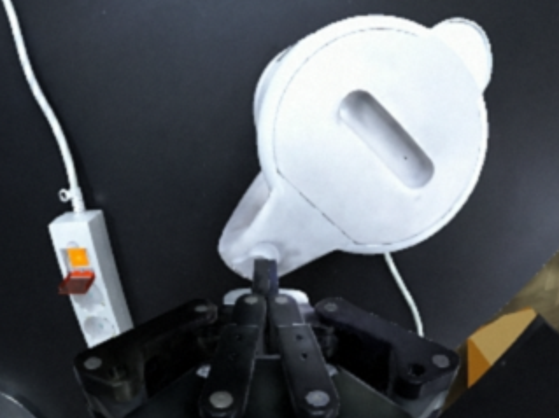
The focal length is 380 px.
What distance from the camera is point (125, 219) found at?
0.368 m

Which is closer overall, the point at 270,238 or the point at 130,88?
the point at 270,238

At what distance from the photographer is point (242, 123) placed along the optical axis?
34.2 centimetres

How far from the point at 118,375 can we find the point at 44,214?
1.107ft

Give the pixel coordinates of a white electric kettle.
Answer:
[379,156]

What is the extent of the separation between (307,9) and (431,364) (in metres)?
0.308

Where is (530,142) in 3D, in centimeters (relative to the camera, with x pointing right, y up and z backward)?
(28.4, 6.9, -35.8)

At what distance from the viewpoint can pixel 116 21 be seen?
0.303 m

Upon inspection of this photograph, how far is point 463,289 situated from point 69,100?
1.595 ft

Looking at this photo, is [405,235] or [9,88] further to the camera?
[9,88]

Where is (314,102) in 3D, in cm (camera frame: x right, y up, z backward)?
(1.6, 4.8, -16.4)

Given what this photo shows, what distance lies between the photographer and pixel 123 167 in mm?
350

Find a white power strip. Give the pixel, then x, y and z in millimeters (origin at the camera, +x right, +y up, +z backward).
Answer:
(77, 229), at (-194, -23, -329)

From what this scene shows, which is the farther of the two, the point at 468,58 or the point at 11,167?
the point at 11,167

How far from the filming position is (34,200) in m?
0.358

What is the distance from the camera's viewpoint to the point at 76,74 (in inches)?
12.50

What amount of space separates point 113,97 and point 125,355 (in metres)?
0.291

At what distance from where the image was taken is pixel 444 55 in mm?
159

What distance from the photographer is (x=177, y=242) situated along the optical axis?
0.378m
